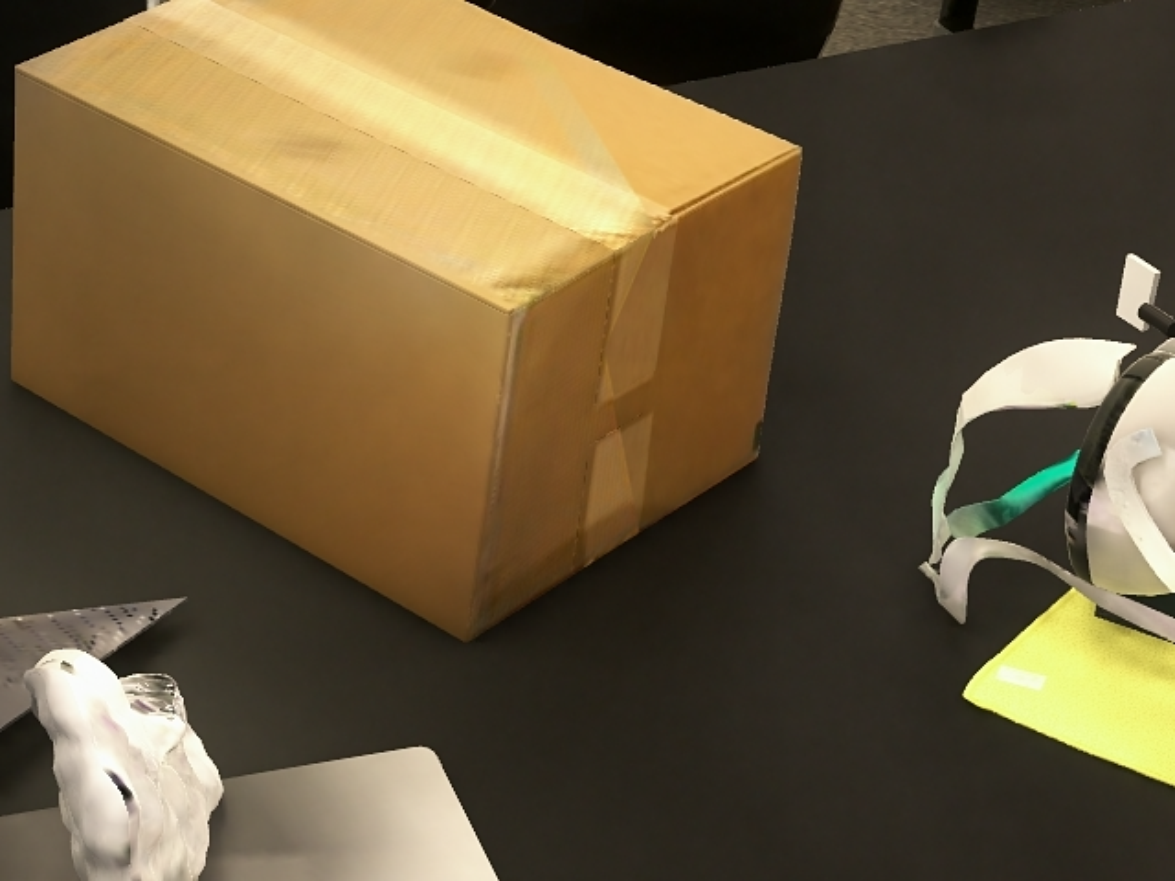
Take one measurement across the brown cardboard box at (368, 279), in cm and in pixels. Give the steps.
Real span ≈ 57.6 cm
Endpoints: (14, 125), (757, 449)
Apparent span = √((757 − 14)² + (449 − 125)²) = 811 px
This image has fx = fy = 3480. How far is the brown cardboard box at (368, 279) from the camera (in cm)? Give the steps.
Distance from the camera = focal length × real span ÷ apparent span = 3480 × 57.6 ÷ 811 = 247.2 cm
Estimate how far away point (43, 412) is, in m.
2.510
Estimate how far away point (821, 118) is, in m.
3.059
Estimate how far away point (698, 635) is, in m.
2.357
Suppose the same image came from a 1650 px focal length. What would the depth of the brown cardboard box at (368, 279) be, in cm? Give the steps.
Distance from the camera = focal length × real span ÷ apparent span = 1650 × 57.6 ÷ 811 = 117.2 cm
